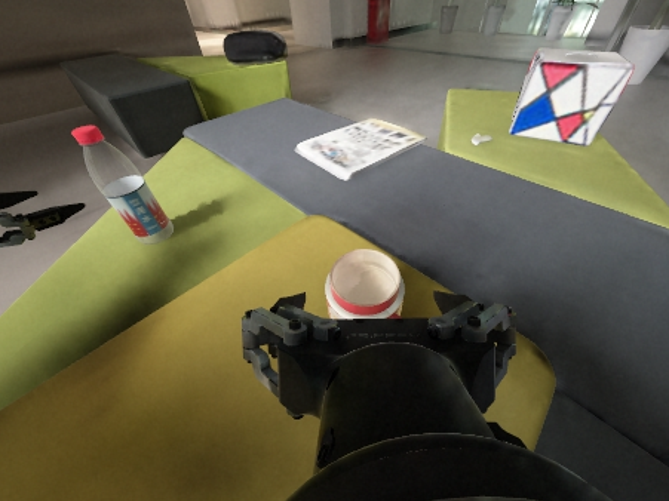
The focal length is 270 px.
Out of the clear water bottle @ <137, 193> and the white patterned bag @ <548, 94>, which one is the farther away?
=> The white patterned bag, I'd say.
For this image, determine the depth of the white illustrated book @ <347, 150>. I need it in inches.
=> Around 31.1 in.
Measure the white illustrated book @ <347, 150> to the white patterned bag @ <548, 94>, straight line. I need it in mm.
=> Straight line: 576 mm.
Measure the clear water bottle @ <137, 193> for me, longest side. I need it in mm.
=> Roughly 200 mm.
